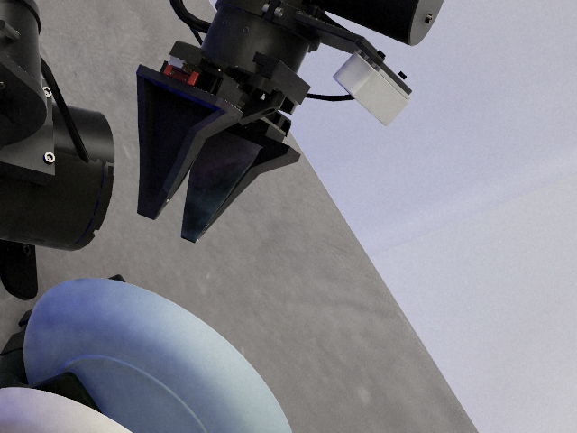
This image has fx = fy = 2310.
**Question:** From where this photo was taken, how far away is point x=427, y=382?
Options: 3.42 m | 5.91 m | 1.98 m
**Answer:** 1.98 m

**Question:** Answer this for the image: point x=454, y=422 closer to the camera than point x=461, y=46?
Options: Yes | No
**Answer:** Yes

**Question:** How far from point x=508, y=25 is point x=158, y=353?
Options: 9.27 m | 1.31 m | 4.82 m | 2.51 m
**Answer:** 1.31 m

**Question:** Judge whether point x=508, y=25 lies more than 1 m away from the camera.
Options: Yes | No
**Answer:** Yes

